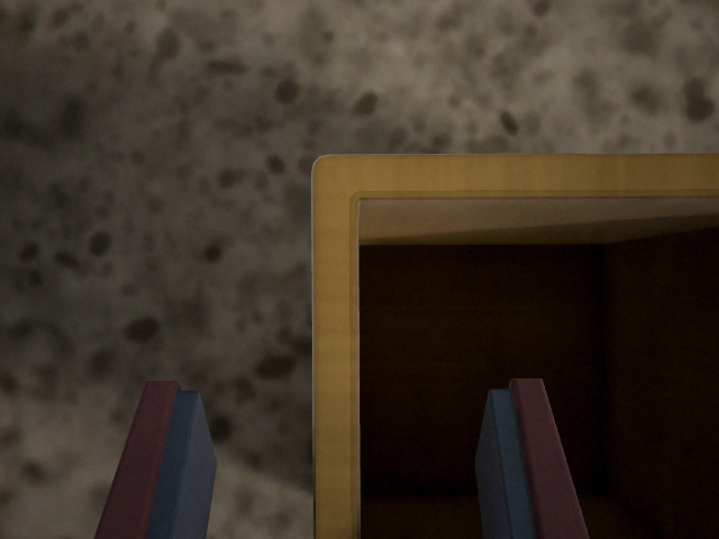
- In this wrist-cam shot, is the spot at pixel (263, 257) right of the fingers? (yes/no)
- No.
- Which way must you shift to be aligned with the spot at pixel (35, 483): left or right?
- Left.
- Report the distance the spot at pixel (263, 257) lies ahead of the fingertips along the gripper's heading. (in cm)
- Approx. 10.9 cm.
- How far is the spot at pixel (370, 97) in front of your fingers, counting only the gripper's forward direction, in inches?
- Approx. 5.7 in.
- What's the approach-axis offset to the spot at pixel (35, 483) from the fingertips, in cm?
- Approx. 5.8 cm.
